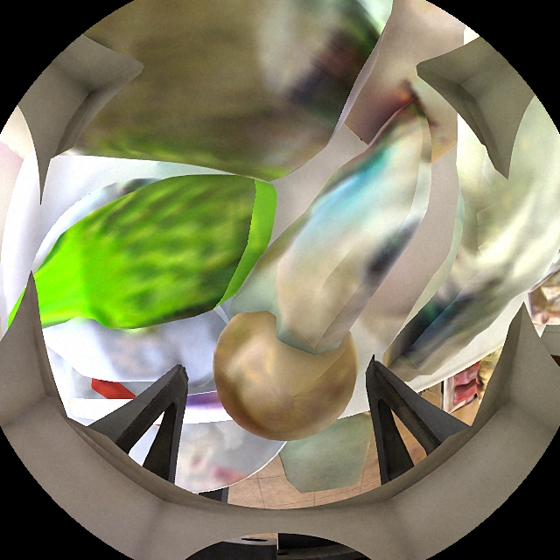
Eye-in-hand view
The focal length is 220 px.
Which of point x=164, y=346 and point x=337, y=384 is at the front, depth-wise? point x=337, y=384
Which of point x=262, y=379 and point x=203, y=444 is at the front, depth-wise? point x=262, y=379
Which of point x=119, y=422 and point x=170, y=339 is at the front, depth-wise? point x=119, y=422
